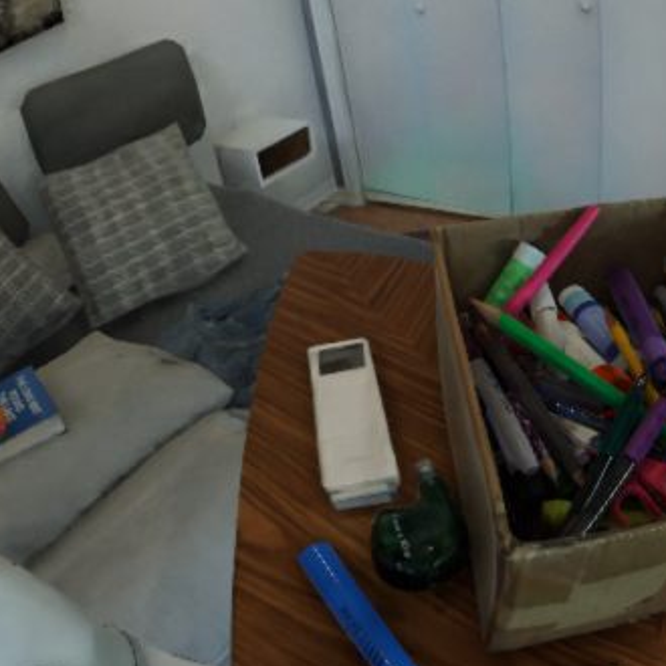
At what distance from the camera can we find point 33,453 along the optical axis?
27.49 inches

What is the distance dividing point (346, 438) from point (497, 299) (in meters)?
0.13

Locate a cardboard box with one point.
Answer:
(580, 594)

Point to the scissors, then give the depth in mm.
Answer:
(658, 471), 246 mm

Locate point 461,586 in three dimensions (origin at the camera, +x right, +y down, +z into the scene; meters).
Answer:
(0.066, 0.136, 0.278)

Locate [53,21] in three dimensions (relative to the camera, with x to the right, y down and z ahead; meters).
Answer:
(-0.942, -0.987, 1.521)

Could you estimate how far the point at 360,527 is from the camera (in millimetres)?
318

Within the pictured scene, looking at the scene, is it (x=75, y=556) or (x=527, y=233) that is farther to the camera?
(x=75, y=556)

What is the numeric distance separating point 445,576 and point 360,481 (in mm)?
77

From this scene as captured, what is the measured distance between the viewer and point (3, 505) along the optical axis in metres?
0.63

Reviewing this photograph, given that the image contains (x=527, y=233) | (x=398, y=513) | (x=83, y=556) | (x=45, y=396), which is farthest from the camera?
(x=45, y=396)

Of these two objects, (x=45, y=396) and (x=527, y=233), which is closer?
(x=527, y=233)

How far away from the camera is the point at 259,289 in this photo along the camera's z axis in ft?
4.38

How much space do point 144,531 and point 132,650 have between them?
35.1 cm

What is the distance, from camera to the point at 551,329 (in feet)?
1.10

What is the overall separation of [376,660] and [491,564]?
70 mm

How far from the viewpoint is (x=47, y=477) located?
0.68 metres

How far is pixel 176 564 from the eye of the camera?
24.46 inches

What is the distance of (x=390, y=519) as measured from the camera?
0.29m
